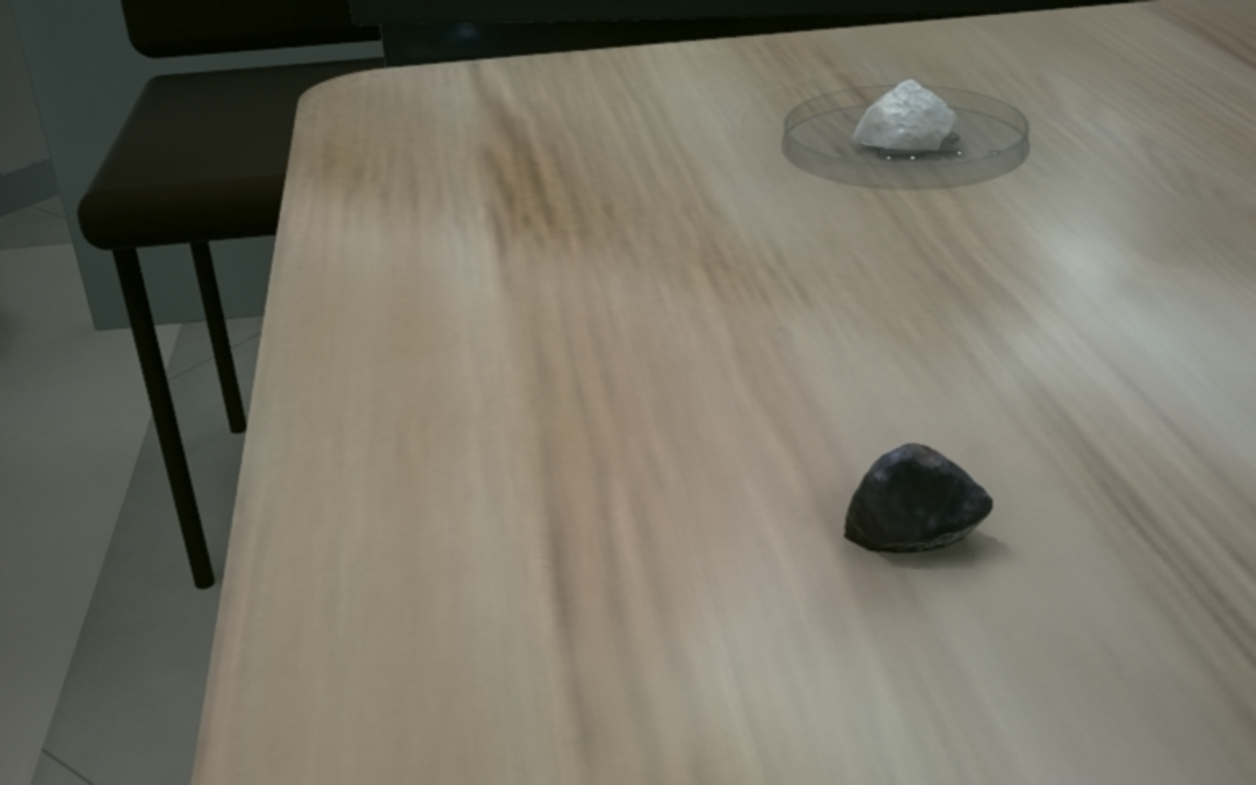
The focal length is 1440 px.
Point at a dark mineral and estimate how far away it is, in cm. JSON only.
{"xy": [880, 515], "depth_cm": 31.9}
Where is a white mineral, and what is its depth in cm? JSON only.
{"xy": [903, 121], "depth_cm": 53.5}
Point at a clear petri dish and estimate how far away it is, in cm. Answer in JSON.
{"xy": [807, 144], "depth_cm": 54.9}
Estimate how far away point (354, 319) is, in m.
0.443
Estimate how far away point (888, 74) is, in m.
0.626
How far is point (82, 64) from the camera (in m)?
1.936
